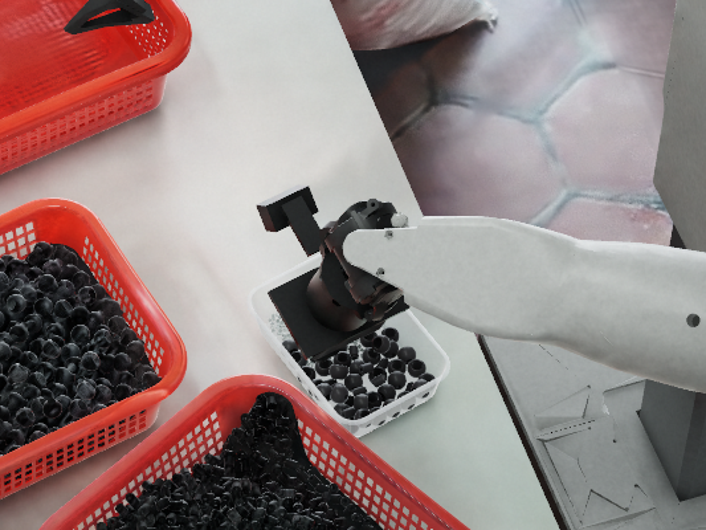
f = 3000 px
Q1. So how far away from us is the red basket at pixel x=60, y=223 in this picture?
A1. about 2.81m

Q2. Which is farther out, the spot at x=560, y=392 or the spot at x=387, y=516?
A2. the spot at x=560, y=392

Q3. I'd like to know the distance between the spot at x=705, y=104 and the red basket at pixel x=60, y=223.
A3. about 0.61m

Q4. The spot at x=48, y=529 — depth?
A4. about 2.58m

